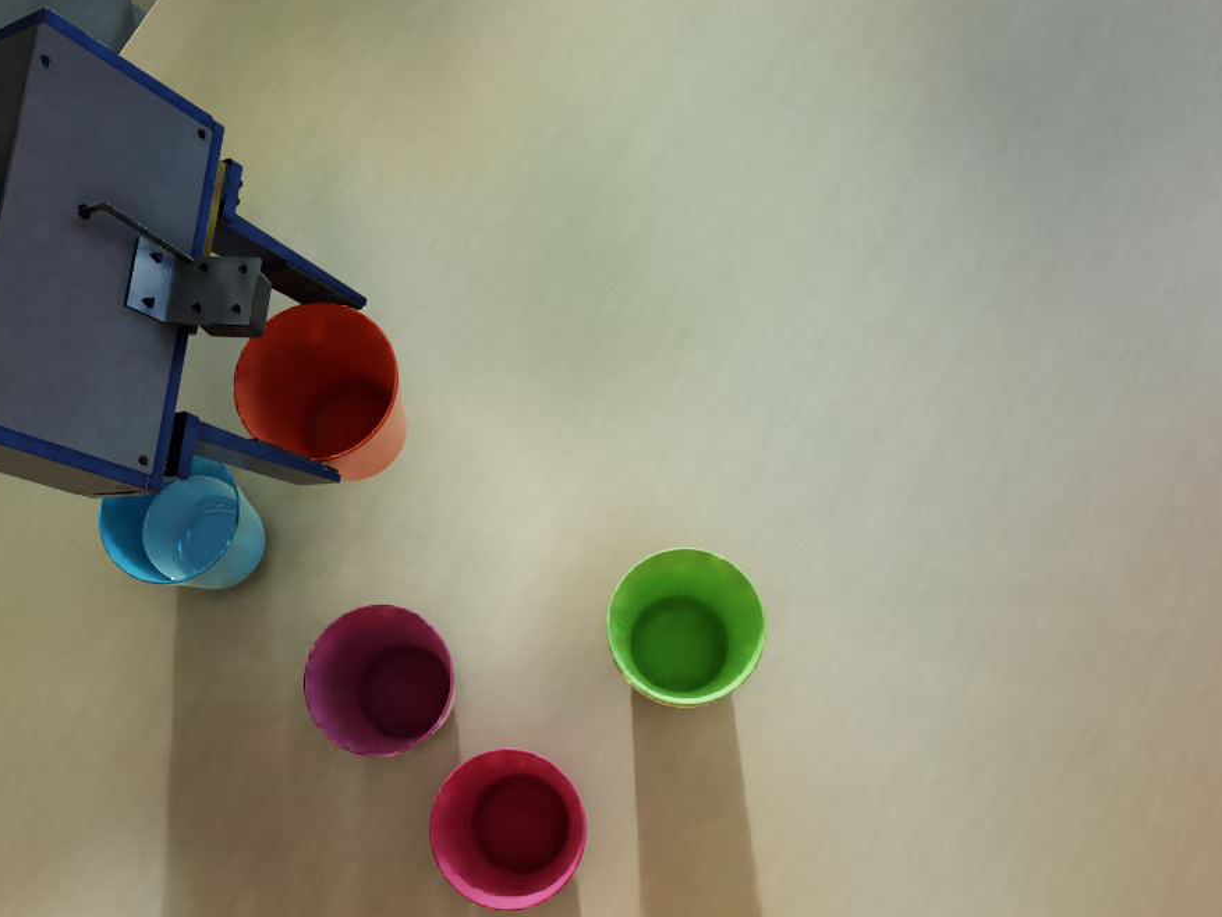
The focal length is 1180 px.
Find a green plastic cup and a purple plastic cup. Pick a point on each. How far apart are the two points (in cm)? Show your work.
Green plastic cup: at (676, 601), depth ≈ 65.5 cm
Purple plastic cup: at (360, 705), depth ≈ 66.9 cm
Offset across the image ≈ 18.8 cm
Depth offset = 66.9 - 65.5 = 1.4 cm
Distance = √(offset across the image² + depth offset²) = √(18.8² + 1.4²) = 18.9 cm
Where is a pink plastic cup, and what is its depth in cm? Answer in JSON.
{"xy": [480, 841], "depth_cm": 65.2}
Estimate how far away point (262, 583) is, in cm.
70.1
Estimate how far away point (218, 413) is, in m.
0.73
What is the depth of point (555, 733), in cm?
66.7
